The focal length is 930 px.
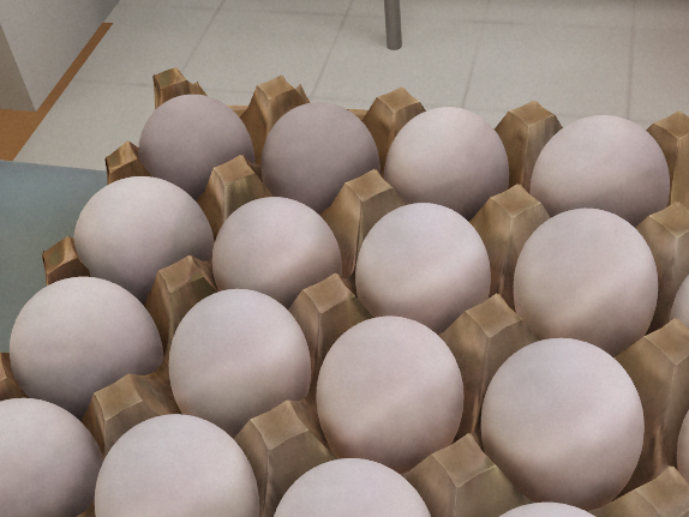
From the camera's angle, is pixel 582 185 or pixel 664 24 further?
pixel 664 24

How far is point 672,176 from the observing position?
12.44 inches

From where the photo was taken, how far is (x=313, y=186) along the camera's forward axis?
0.319 m

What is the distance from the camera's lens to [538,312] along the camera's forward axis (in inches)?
10.90

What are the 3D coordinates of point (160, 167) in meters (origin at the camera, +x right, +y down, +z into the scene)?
(-0.065, -0.032, 0.331)

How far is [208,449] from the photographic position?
0.235 meters

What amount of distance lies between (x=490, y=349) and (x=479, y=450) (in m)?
0.036

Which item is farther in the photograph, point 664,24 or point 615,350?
point 664,24

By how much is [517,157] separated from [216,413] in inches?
5.69

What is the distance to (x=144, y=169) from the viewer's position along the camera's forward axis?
0.332 m

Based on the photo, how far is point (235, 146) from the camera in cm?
33.5

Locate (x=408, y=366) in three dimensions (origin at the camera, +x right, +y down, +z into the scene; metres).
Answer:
(0.017, 0.028, 0.246)

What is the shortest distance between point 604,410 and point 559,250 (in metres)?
0.055

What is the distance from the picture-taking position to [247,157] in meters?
0.341

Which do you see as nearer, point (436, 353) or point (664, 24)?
point (436, 353)

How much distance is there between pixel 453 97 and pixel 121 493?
1.723 m

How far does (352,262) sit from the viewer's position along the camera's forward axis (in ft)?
1.034
